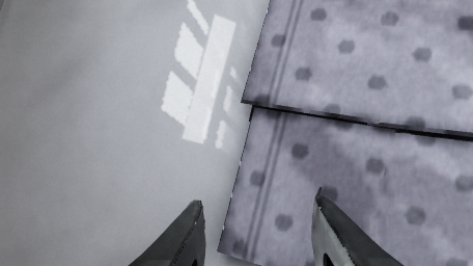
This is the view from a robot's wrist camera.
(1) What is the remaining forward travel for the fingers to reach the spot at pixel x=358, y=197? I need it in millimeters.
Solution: 27
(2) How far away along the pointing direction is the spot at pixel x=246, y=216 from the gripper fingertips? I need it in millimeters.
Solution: 29
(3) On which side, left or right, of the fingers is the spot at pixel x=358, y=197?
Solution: right
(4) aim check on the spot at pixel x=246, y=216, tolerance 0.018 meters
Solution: no
